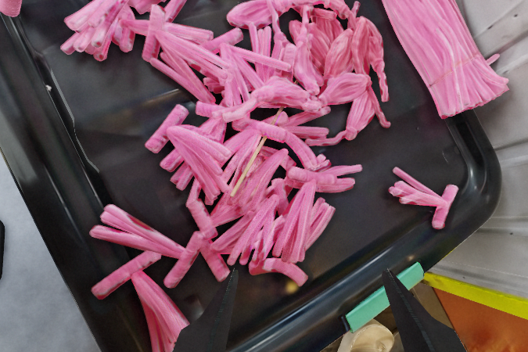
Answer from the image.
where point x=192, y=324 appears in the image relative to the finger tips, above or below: below
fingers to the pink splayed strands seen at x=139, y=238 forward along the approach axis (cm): 6.1
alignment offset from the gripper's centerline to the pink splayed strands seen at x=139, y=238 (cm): left: 14.1 and down: 3.9
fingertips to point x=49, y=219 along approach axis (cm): 6.5
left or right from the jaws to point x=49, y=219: left
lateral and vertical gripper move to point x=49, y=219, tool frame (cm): left: 21.3 and down: 2.0
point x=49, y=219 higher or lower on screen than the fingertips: higher
